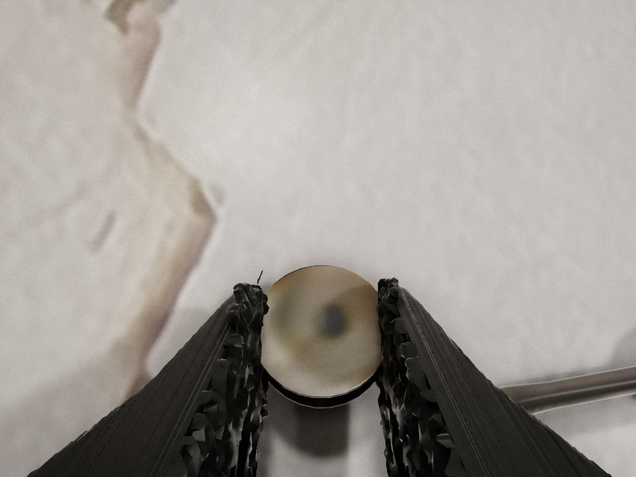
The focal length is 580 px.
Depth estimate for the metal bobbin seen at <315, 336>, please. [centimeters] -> 9.7 cm
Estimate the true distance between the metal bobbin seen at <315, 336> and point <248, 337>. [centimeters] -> 1.8 cm
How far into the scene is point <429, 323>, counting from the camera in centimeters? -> 8.0 cm
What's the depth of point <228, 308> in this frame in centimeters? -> 8.0 cm
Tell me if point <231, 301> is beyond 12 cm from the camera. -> no
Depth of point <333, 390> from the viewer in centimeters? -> 9.3 cm
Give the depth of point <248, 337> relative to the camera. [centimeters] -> 8.2 cm
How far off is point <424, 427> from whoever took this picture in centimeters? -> 6.0 cm
